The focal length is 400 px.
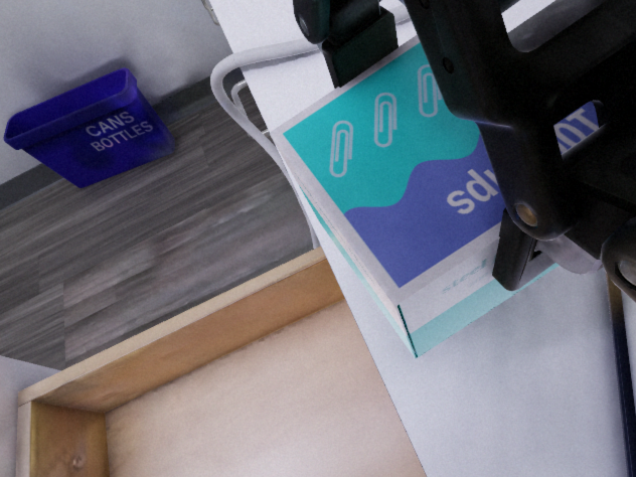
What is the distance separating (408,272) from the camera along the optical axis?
93 mm

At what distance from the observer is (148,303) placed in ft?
4.331

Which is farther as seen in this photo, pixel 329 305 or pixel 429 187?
pixel 329 305

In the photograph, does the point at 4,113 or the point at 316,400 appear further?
the point at 4,113

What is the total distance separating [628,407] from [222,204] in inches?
54.56

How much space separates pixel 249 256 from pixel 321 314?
0.959 m

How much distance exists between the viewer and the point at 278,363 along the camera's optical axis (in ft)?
1.185

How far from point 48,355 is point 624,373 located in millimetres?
1591

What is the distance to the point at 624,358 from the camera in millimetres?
156

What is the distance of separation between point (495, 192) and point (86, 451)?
0.397m

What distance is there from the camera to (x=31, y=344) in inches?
53.82

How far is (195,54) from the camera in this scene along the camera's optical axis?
1.578 m

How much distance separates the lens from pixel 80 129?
1.453 m

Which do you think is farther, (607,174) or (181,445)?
(181,445)

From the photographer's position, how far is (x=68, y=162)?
1565 millimetres

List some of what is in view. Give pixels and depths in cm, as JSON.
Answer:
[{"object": "blue recycling bin", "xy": [69, 129], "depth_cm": 144.4}]

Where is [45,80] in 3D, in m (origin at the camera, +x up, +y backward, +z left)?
(0.559, -1.456, 0.968)

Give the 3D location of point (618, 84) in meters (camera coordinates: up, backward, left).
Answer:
(0.025, -0.067, -0.049)
